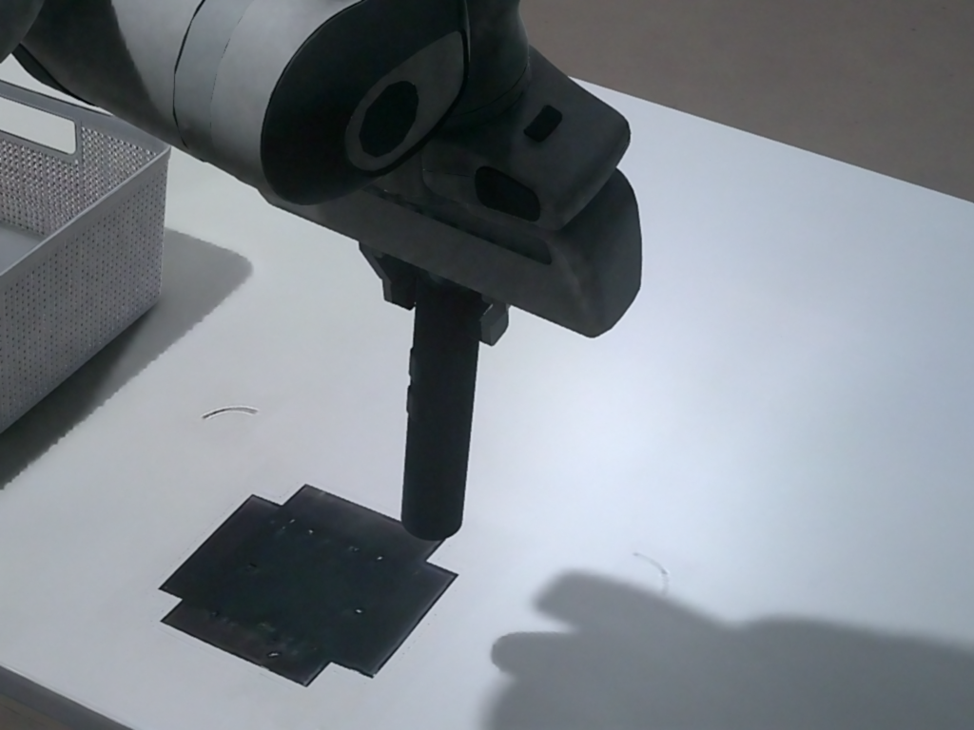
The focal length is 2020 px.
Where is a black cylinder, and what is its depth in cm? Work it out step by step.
Pixel: (423, 509)
Opposite edges: (406, 402), (473, 408)
Size in pixels = √((473 − 406)² + (408 − 402)²) = 67 px
Physical size ≈ 3.5 cm
Depth = focal length × physical size ÷ size in pixels = 2020 × 3.5 ÷ 67 = 105.5 cm
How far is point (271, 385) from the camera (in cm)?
137.2
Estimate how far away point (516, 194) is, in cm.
86.7
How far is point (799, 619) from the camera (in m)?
1.219
